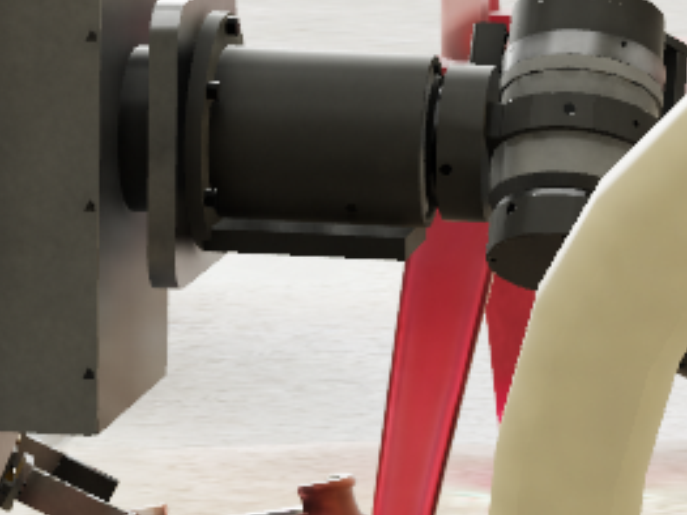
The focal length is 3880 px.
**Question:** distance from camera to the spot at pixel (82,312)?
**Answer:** about 2.0 metres

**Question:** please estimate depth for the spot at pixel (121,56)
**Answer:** about 2.1 metres

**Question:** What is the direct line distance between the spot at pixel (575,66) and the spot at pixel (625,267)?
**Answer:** about 1.0 metres

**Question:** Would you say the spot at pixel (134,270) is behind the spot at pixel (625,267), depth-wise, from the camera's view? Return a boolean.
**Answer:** true

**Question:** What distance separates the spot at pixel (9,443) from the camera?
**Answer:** about 2.2 metres

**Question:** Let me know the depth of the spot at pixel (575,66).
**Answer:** about 2.0 metres

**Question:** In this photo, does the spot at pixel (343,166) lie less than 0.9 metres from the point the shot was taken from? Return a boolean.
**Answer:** false

